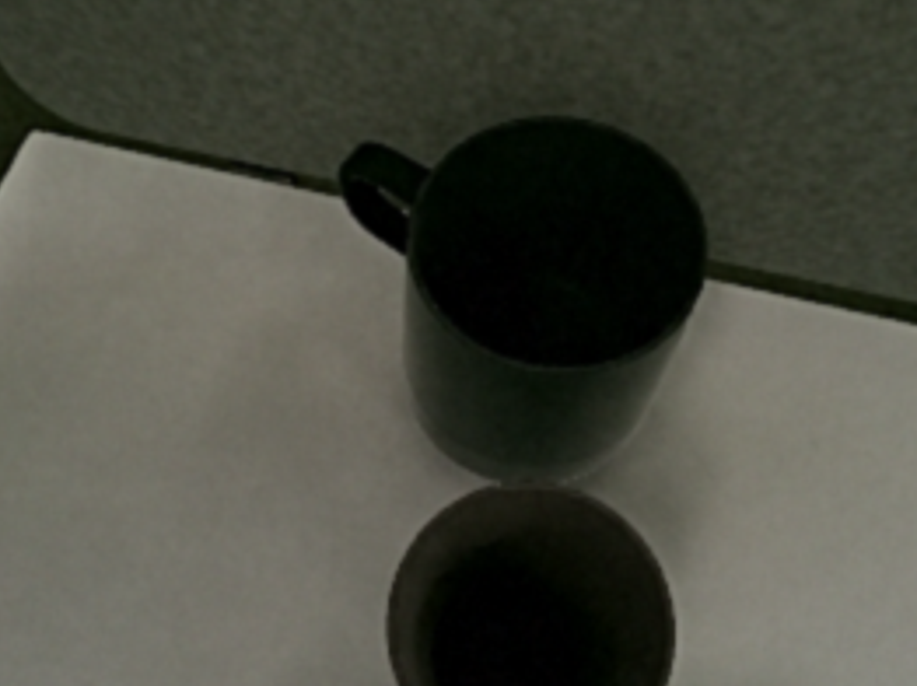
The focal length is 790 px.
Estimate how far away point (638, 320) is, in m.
0.376
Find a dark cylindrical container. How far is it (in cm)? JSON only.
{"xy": [558, 344], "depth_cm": 39.0}
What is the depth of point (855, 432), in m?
0.381
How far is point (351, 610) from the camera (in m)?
0.347
